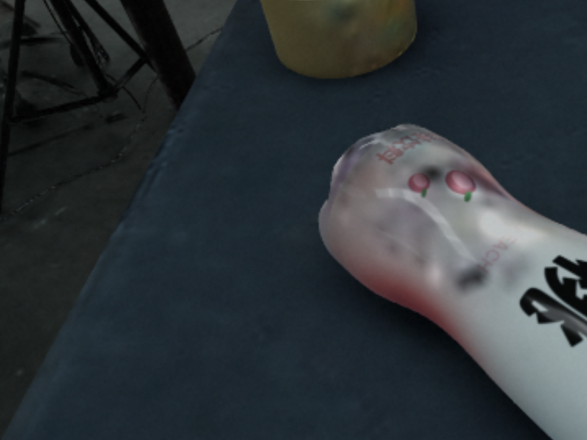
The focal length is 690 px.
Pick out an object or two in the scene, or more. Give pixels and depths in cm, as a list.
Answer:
- bottle (491, 277): 21.5 cm

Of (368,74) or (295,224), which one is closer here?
(295,224)

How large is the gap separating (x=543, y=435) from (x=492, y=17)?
0.27 metres

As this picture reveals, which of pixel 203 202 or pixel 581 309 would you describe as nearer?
pixel 581 309

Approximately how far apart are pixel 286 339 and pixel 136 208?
123 millimetres

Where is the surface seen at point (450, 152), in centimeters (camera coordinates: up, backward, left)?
(2.5, -25.0, -5.8)

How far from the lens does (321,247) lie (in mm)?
318

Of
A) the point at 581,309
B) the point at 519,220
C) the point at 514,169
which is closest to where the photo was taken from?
the point at 581,309

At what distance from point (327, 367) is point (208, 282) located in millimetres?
76

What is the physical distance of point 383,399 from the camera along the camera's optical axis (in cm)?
25.9

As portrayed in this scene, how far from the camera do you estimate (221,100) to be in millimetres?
413

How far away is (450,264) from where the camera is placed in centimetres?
22.6

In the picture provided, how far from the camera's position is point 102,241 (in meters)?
1.49

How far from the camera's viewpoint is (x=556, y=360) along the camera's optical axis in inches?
7.57

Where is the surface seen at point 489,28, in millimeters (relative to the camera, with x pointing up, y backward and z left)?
(115, -402, -118)

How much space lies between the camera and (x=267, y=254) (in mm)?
323

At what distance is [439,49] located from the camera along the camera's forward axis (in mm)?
399

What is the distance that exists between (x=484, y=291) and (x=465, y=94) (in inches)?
7.12
